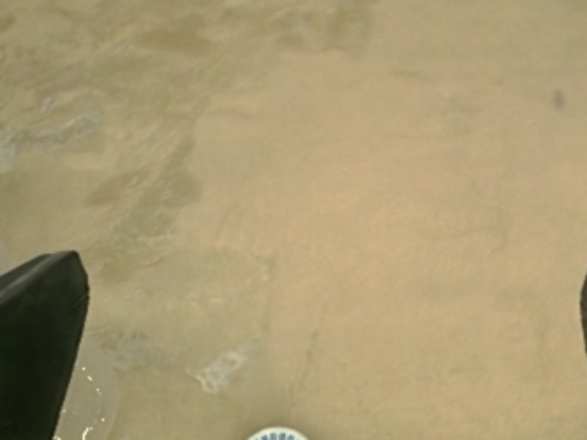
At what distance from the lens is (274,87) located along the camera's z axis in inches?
15.15

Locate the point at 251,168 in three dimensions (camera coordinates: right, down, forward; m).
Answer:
(-0.018, -0.023, 0.364)

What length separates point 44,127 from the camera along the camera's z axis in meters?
0.385

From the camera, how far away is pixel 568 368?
30.7 cm

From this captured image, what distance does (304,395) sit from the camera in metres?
0.313

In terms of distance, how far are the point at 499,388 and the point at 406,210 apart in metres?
0.083

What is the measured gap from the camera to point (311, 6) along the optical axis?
1.339 ft

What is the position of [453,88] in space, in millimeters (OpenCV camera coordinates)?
(75, -61, 375)

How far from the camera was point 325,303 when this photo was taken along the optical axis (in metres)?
0.330

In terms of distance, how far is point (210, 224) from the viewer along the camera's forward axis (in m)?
0.352

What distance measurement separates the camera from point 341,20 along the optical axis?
40.2cm

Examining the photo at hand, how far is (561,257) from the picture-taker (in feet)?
1.079

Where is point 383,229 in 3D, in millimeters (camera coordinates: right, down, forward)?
(38, 4, 343)
